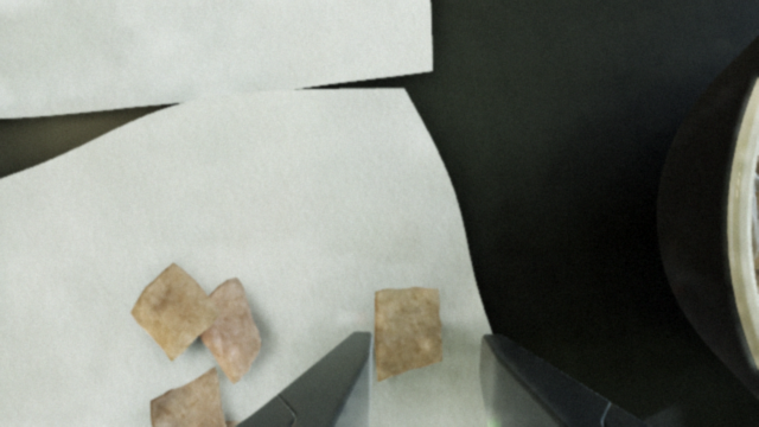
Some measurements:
- Is the surface at (569, 197) to the gripper's left or to its right?
- right
- Sideways, where's the surface at (450, 146) compared to the fingertips in cm?
- right 0.9 centimeters
- How far must I push the gripper forward so the fingertips line up with the surface at (450, 146) in cm?
- 4.4 centimeters
- Compute the x-y correction (gripper frame, no approach) needed to point the gripper at the surface at (337, 154). Answer in cm.
- left 2.3 centimeters / up 3.9 centimeters
- What's the forward offset of the surface at (337, 154) from the fingertips along the tool axis in cm?
- 4.0 centimeters
- Please report the distance between the lens and the surface at (569, 197). Answer in cm.
- 14.0 centimeters
